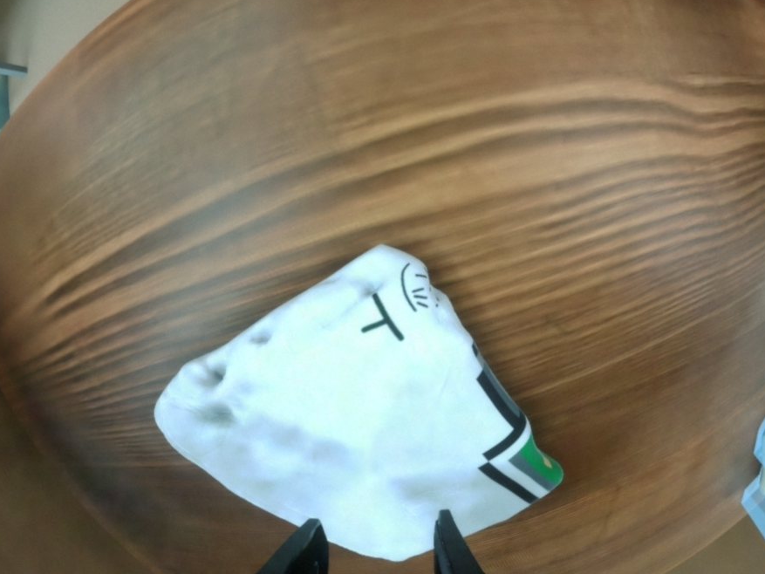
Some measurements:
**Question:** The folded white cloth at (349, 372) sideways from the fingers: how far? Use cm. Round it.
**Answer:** 1 cm left.

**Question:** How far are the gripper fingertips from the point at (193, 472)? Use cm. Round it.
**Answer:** 16 cm.

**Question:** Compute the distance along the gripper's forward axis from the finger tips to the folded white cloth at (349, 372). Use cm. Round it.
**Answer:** 4 cm.

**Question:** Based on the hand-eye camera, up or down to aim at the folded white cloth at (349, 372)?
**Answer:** Up.

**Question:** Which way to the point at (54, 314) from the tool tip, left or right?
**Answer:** Left.

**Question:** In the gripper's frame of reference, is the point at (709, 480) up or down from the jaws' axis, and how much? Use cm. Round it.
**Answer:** 15 cm down.

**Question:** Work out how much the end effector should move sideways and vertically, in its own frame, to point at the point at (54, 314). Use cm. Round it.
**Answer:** 22 cm left, then 4 cm up.

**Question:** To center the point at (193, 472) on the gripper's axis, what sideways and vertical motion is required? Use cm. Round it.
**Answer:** 13 cm left, then 7 cm down.

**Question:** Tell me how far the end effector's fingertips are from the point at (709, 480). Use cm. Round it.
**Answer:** 38 cm.

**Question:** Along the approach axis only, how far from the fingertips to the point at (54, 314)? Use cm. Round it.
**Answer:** 7 cm.

